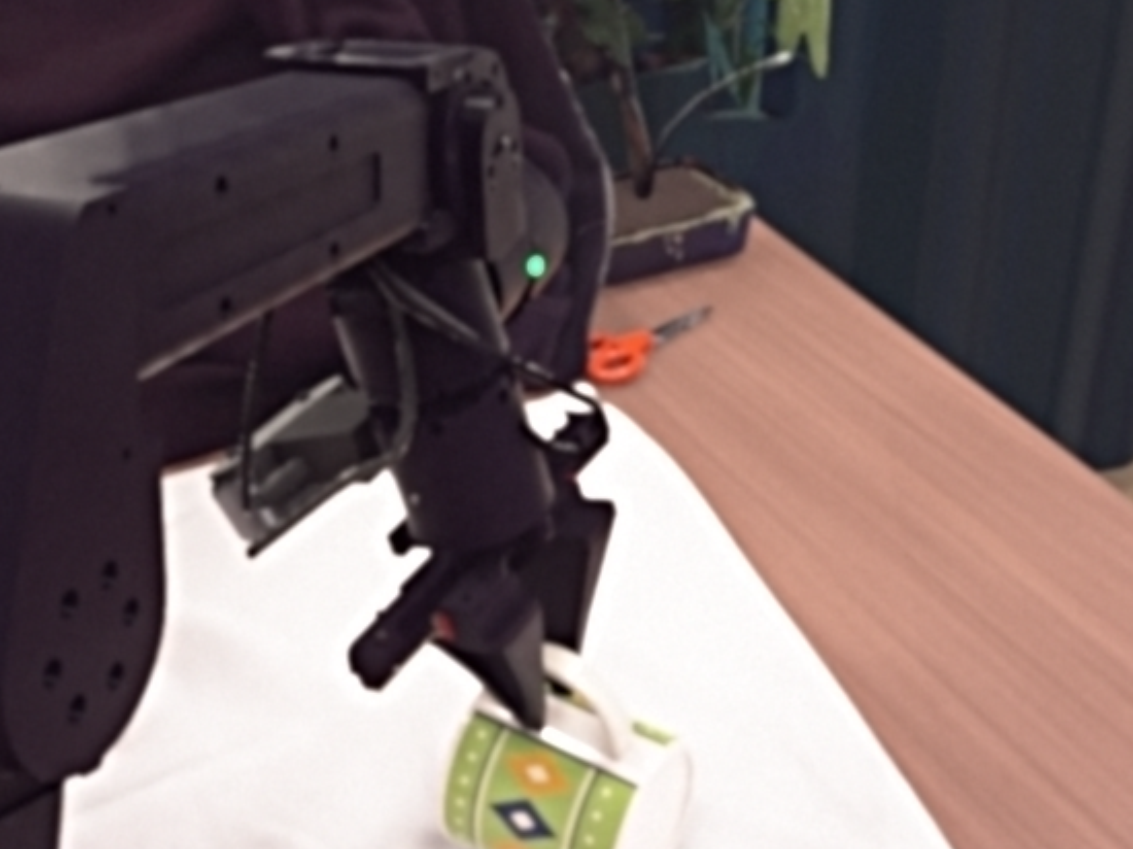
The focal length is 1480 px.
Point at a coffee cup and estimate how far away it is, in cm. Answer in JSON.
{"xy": [616, 784], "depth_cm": 58.3}
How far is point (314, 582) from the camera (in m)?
0.823
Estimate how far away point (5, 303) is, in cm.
27.5
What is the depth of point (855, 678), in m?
0.729
